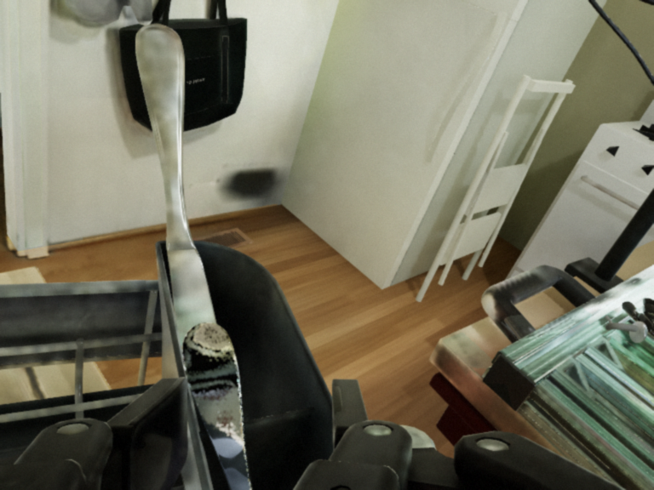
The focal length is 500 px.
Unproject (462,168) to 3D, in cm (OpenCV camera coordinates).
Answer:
(54.2, -30.8, 200.9)

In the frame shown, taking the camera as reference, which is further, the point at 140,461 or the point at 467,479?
the point at 140,461

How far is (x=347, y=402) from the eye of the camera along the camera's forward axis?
0.111 meters

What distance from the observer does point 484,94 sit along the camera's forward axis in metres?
1.769

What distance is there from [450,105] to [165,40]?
1.661m

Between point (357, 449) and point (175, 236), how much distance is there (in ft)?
0.612

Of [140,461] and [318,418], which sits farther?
[318,418]

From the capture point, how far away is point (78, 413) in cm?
27.5

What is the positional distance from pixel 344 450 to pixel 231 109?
1.937m

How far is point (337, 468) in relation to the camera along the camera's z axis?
6.3cm

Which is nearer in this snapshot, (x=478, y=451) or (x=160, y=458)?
(x=478, y=451)

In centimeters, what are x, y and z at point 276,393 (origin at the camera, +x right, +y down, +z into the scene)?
(-2.3, 6.6, 22.5)

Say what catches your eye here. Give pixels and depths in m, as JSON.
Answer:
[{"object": "silver utensil", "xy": [161, 79], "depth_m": 0.260}]

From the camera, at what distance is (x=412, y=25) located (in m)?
1.838

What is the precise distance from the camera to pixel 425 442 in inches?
3.79

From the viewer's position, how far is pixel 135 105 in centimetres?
165.8

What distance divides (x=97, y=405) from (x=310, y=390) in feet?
0.479

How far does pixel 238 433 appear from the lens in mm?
178
